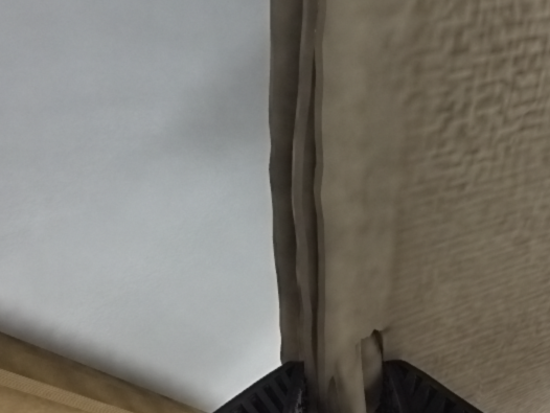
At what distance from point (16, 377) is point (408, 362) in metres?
0.248

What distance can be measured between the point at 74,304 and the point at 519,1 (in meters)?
0.294

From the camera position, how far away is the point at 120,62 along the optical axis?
239 mm

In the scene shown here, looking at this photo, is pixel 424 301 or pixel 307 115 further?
pixel 424 301

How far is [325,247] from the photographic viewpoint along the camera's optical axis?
0.241 ft

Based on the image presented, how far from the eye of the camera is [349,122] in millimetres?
63

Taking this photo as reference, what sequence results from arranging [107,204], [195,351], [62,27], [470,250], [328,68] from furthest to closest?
1. [195,351]
2. [107,204]
3. [62,27]
4. [470,250]
5. [328,68]

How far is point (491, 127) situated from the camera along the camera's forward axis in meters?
0.071

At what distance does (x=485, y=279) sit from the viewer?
0.298 ft

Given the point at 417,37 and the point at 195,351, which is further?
the point at 195,351

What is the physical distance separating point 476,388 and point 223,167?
0.688ft

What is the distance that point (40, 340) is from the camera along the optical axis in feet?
1.034

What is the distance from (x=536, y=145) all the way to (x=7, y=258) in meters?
0.260

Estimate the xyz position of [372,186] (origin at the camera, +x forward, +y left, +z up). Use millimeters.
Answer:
(70, -13, 3)

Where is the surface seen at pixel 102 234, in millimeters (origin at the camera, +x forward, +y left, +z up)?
(291, 87, -13)

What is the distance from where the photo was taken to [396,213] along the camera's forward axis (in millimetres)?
74

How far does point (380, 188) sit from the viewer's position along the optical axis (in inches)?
2.78
